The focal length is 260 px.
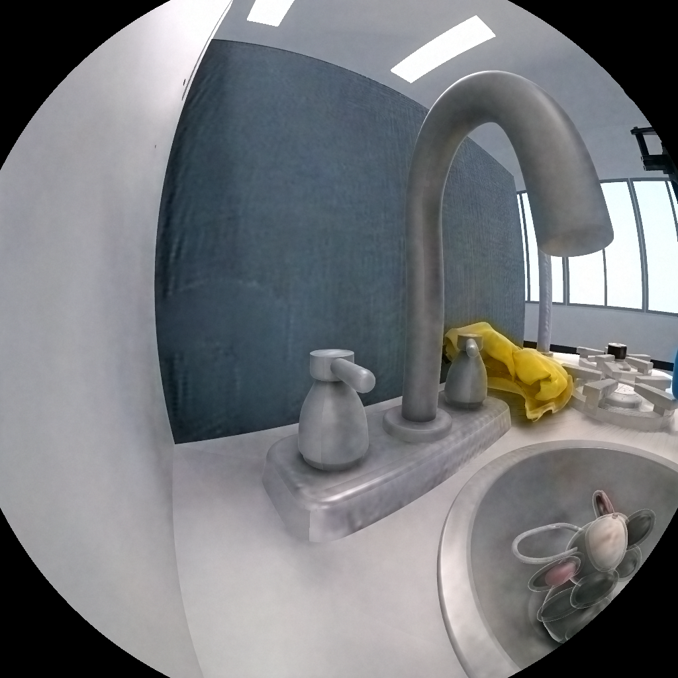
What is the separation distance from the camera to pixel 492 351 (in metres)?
0.166

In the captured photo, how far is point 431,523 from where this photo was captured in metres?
0.074

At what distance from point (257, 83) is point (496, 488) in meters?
0.287

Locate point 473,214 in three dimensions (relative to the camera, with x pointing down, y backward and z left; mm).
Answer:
(-145, -253, -156)

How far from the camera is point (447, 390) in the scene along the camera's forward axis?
0.151 metres

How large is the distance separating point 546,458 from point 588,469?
1.44 inches

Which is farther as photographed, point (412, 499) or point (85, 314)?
point (412, 499)

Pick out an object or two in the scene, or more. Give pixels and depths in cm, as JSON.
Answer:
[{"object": "plush toy", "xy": [530, 561], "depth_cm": 5.7}, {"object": "spout", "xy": [567, 172], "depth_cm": 2.9}, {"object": "tap handle", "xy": [318, 442], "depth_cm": 8.8}]

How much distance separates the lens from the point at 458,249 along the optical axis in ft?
0.787

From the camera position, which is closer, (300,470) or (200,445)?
(300,470)

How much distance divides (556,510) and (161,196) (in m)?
0.287

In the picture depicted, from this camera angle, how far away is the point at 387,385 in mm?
206

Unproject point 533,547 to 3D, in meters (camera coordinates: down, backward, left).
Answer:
(0.114, -0.081, -0.107)

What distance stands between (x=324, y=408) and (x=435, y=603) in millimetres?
75

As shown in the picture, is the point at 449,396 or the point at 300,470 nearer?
the point at 300,470

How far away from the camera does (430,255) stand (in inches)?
4.25

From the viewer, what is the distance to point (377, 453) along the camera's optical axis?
10.4 cm

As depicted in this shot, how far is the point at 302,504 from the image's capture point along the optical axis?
0.073 m
